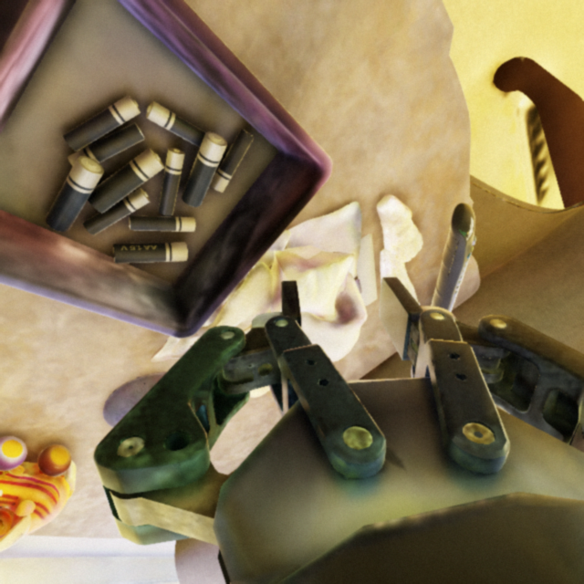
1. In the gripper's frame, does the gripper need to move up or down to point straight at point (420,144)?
up
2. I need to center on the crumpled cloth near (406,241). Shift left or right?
right
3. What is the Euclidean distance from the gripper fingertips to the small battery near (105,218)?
16 cm
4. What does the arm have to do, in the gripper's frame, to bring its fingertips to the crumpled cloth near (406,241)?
right: 10 cm, down: 4 cm and forward: 20 cm
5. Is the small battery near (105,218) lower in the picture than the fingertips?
no
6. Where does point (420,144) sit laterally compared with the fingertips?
right: 10 cm
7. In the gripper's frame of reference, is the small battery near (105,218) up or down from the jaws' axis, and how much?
up: 2 cm
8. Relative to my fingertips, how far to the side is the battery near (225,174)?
left: 6 cm
